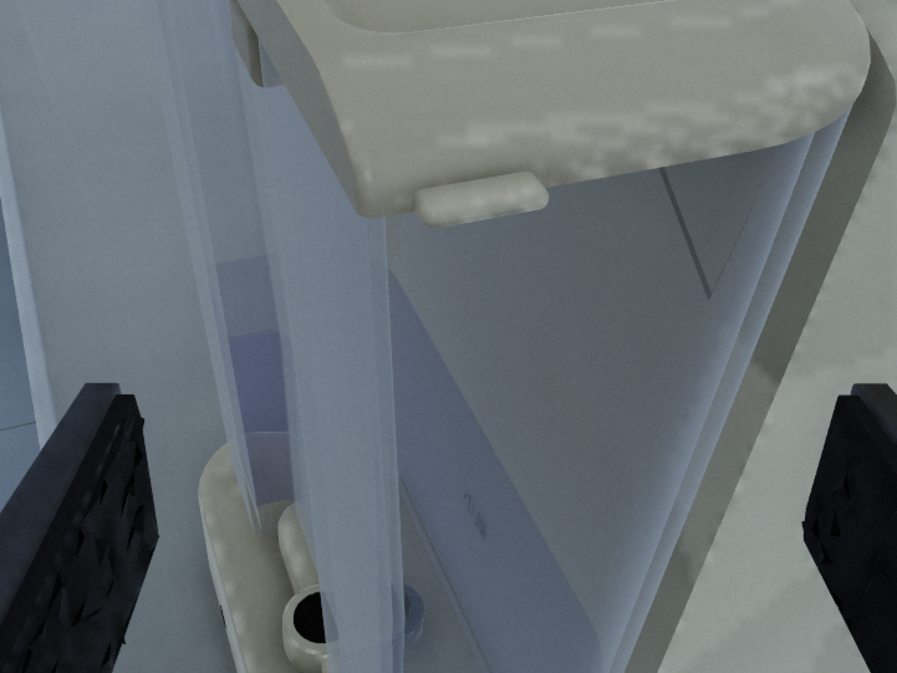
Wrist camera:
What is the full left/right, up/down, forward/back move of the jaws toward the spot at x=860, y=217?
right: 4.8 cm, up: 2.5 cm, forward: 1.9 cm
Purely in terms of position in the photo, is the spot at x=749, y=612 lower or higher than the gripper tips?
lower
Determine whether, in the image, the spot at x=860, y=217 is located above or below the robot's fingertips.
above
